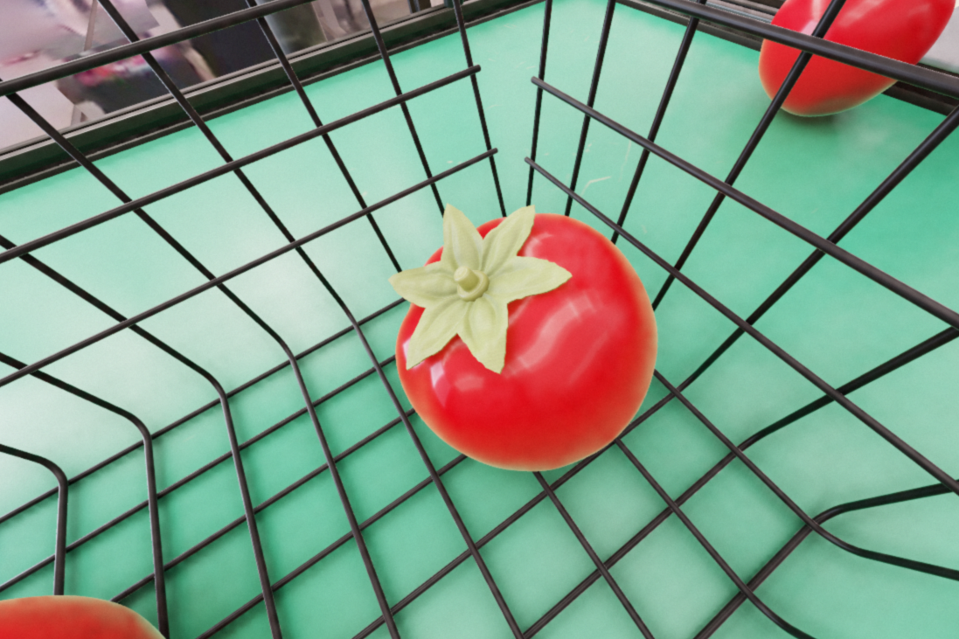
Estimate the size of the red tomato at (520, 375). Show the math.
Physical span ≈ 5.9 cm
Edge pixels: (519, 470), (524, 207)
Span in pixels = √((524 - 519)² + (470 - 207)²) = 263 px
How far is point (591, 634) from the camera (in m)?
0.09
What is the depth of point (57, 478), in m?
0.12
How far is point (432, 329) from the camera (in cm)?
7.4
